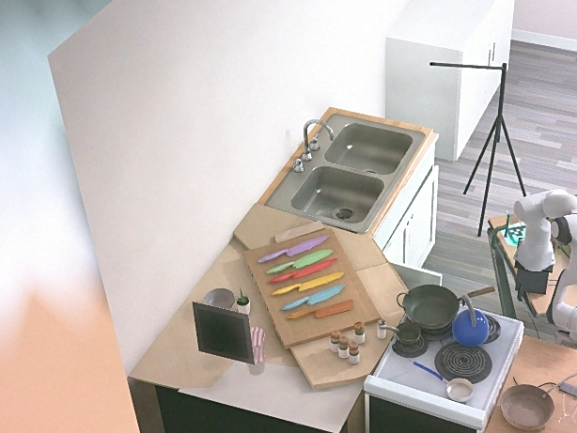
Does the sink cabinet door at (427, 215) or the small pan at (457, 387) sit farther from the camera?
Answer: The sink cabinet door.
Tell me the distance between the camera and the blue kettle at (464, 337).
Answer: Approximately 4.18 m.
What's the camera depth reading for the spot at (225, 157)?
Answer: Approximately 4.64 m.
